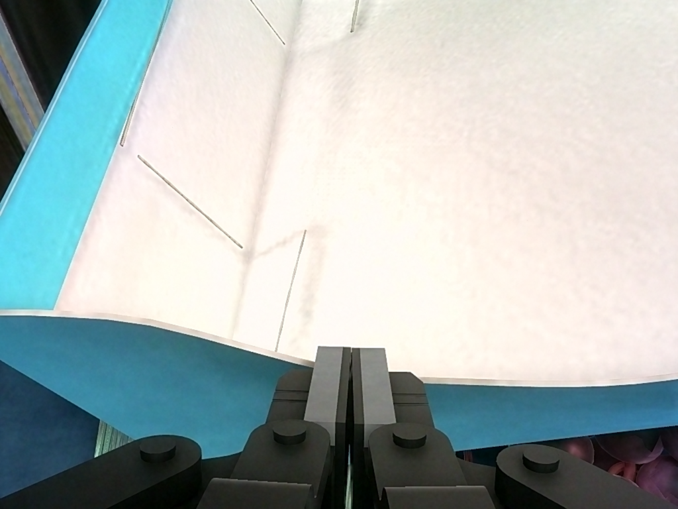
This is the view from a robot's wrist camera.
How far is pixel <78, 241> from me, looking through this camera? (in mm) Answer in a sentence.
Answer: In this image, the depth of pixel <78, 241> is roughly 214 mm.
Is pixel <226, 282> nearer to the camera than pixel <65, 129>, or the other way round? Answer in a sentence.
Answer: Looking at pixel <65, 129> and pixel <226, 282>, what sits nearer the lens is pixel <65, 129>.
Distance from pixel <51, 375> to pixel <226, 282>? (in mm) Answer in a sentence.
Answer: In the real scene, pixel <226, 282> and pixel <51, 375> are separated by 92 mm, point to point.
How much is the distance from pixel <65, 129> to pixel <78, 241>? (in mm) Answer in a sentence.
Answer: A string stretched from pixel <65, 129> to pixel <78, 241> would measure 34 mm.
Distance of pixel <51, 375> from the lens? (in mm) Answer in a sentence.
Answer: In camera coordinates, pixel <51, 375> has a depth of 186 mm.
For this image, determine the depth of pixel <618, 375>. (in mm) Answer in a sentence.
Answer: Judging by eye, pixel <618, 375> is 197 mm from the camera.
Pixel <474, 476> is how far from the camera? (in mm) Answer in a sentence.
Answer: The depth of pixel <474, 476> is 113 mm.
